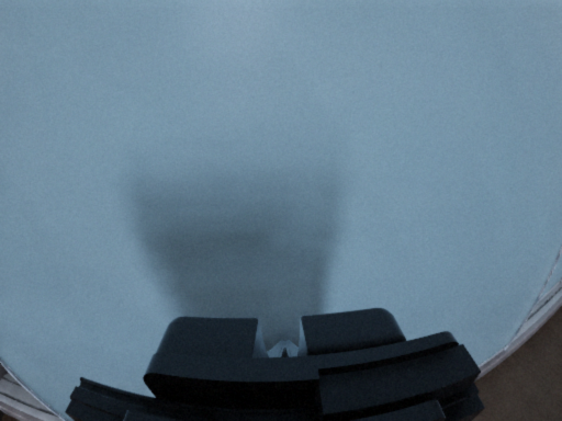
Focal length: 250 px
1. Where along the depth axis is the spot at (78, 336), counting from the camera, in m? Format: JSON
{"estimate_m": 0.119}
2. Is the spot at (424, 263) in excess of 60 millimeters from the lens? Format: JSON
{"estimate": true}
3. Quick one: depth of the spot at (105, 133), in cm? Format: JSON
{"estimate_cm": 8.3}
